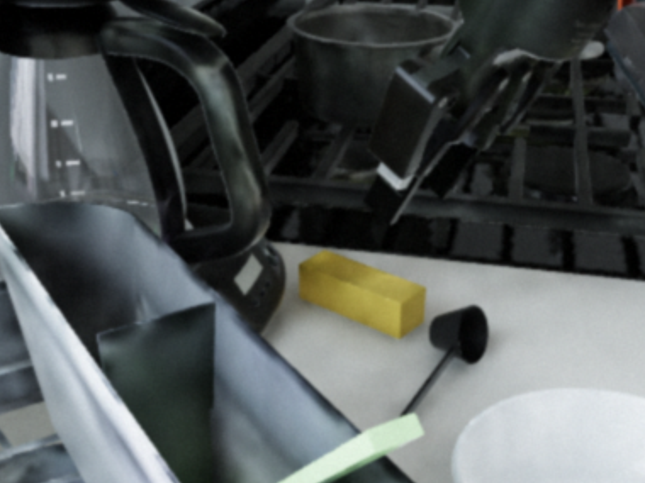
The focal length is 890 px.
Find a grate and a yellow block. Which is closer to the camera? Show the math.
Grate: at (437, 207), depth ≈ 65.2 cm
Yellow block: at (338, 275), depth ≈ 57.4 cm
Comparison: 57.4 < 65.2
Closer to the camera: yellow block
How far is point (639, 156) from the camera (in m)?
0.73
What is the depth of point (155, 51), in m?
0.46
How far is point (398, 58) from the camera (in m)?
0.74
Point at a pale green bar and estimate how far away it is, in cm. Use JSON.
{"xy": [358, 455], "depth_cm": 18.3}
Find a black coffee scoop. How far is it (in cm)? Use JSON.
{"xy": [460, 341], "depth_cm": 54.8}
